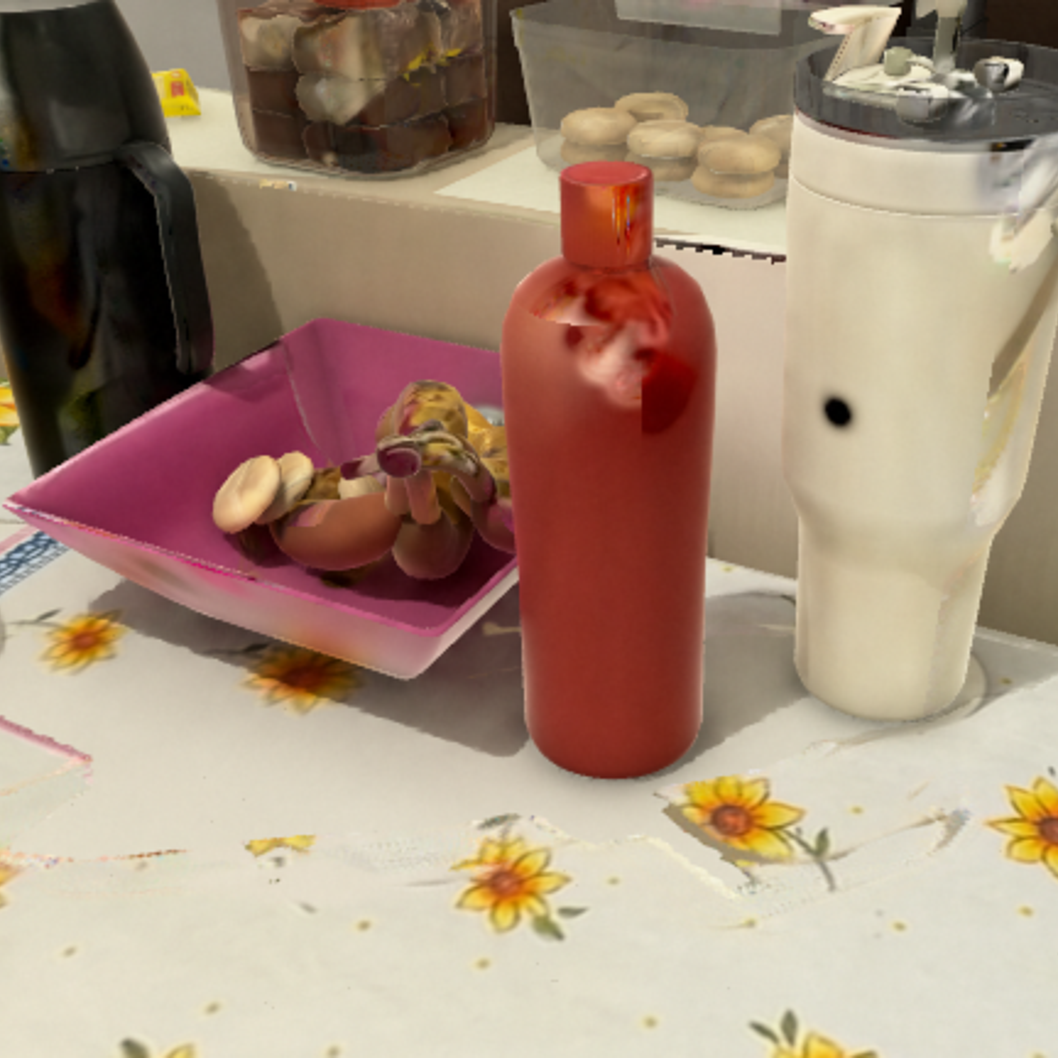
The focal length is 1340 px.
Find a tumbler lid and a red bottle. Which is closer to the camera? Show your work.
Tumbler lid: pixel (1029, 84), depth ≈ 49.6 cm
Red bottle: pixel (630, 344), depth ≈ 44.6 cm
Depths: 44.6 < 49.6
Answer: red bottle
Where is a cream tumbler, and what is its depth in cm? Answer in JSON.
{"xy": [926, 366], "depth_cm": 47.1}
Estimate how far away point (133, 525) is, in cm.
64.3
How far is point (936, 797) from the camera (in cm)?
53.2
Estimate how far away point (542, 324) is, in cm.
45.3
